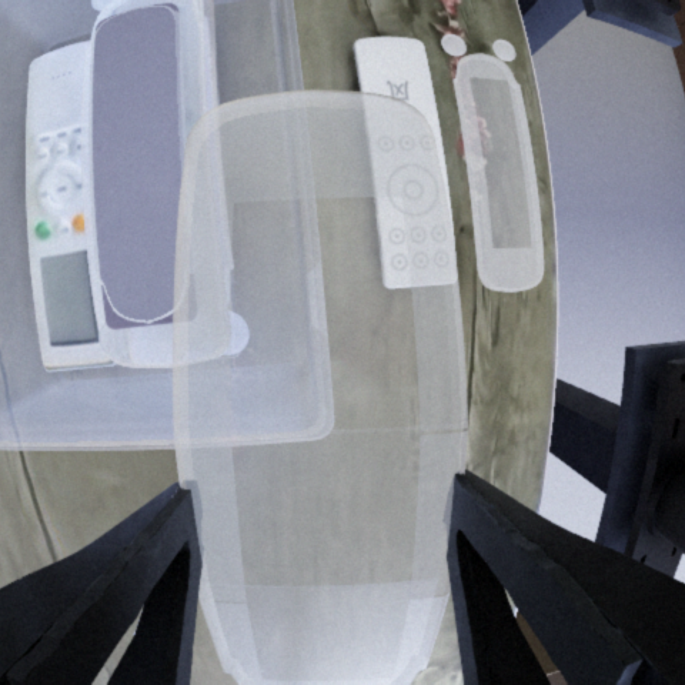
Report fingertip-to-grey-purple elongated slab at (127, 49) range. The fingertips are 19.9 centimetres from the grey-purple elongated slab at (127, 49).
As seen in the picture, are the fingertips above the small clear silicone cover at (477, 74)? No.
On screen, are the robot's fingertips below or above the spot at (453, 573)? The robot's fingertips appear above the spot at (453, 573) in the shot.
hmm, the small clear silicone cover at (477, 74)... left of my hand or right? Right, judging by the image.
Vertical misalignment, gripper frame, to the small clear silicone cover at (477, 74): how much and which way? 12.9 centimetres up in the wrist view.
